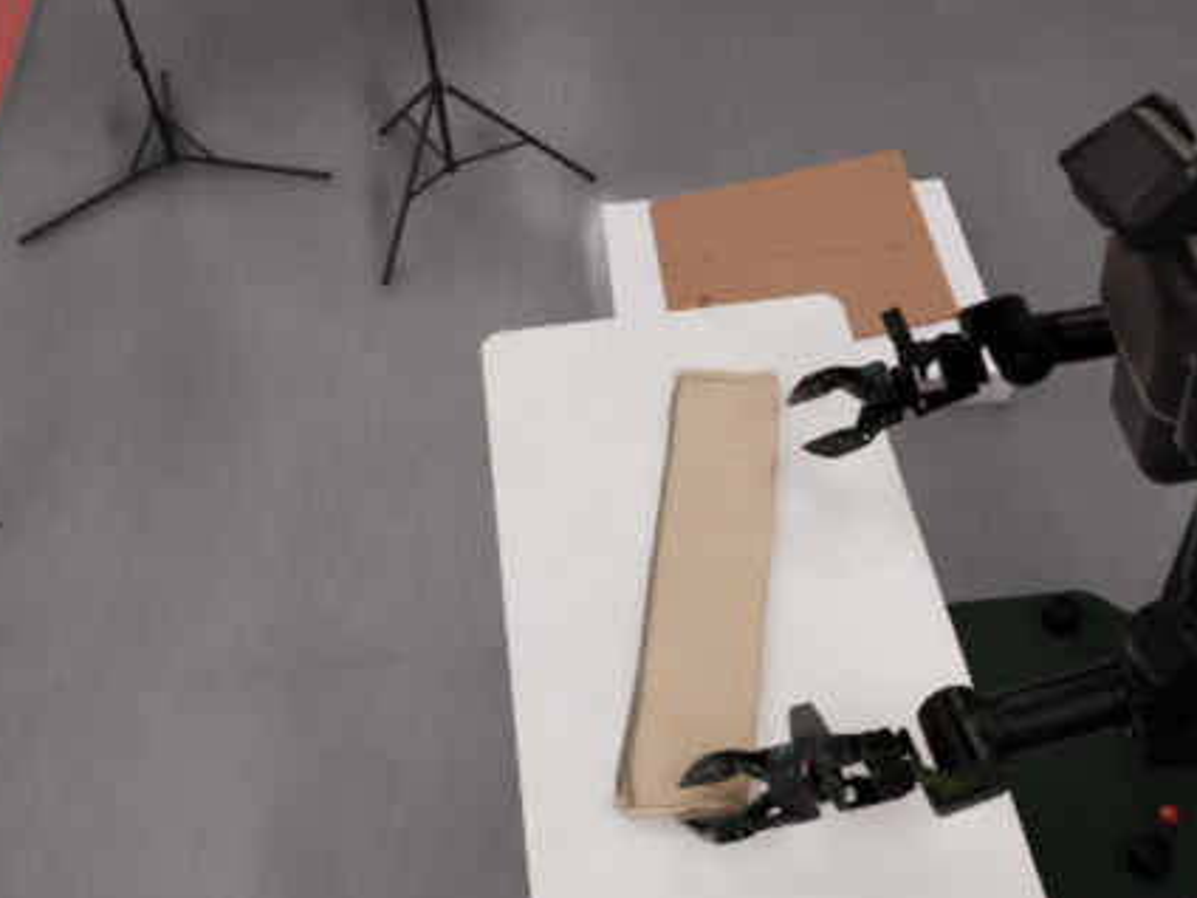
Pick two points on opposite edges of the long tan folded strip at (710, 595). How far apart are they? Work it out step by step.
Physical size ≈ 16.9 cm
Edges: (647, 587), (767, 603)
Size in pixels = √((767 − 647)² + (603 − 587)²) = 121 px
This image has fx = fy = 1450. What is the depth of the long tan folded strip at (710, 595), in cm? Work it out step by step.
Distance = focal length × physical size / size in pixels = 1450 × 16.9 / 121 = 202.5 cm
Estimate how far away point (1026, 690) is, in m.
1.641
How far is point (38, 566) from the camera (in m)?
3.213
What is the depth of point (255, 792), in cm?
279.5
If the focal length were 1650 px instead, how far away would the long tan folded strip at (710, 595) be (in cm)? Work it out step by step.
Distance = focal length × physical size / size in pixels = 1650 × 16.9 / 121 = 230.5 cm
